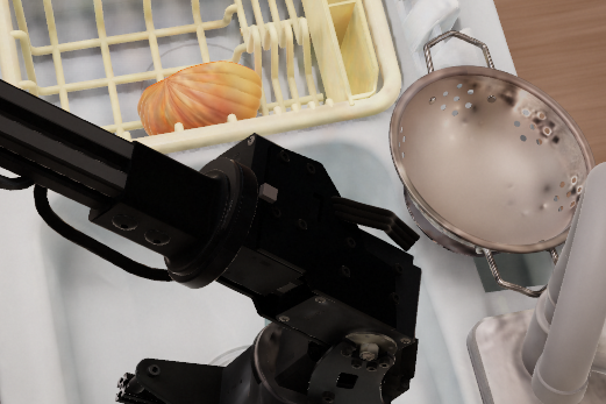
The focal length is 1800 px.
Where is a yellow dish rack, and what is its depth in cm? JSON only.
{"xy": [343, 41], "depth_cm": 92.0}
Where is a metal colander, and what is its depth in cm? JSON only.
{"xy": [472, 151], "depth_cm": 85.6}
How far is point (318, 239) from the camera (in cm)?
65.0
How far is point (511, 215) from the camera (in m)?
0.843
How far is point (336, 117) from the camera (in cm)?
86.1
